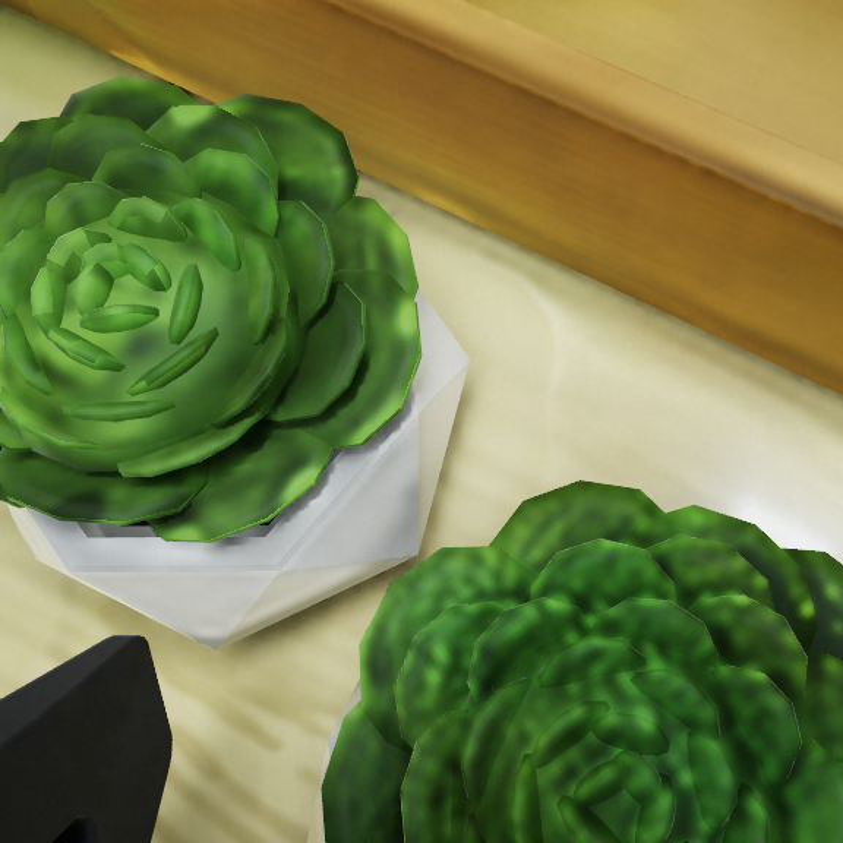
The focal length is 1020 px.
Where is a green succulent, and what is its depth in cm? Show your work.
Location: (240, 458)
Edges: (234, 98), (234, 642)
Apparent size = 642 - 98 = 544 px
True size ≈ 7.2 cm
Distance from the camera = focal length · true size / apparent size = 1020 · 7.2 / 544 = 13.5 cm
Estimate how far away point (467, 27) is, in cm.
13.3
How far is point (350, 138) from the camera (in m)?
0.168
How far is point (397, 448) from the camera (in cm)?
13.1
